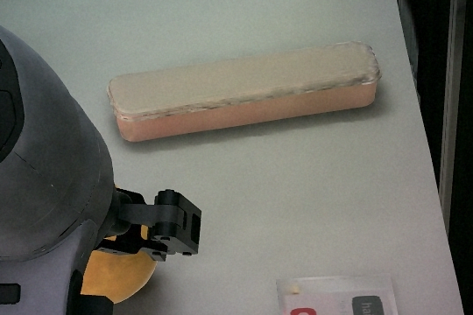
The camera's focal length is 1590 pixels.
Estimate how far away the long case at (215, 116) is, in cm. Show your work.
Actual size ~ 18.3 cm
Opposite edges: (119, 129), (374, 96)
Apparent size = sqrt((374 - 119)**2 + (129 - 96)**2) = 257 px
Distance = focal length * actual size / apparent size = 1590 * 18.3 / 257 = 113.2 cm
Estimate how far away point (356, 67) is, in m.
1.124
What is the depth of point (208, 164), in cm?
108.6
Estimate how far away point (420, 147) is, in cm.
110.1
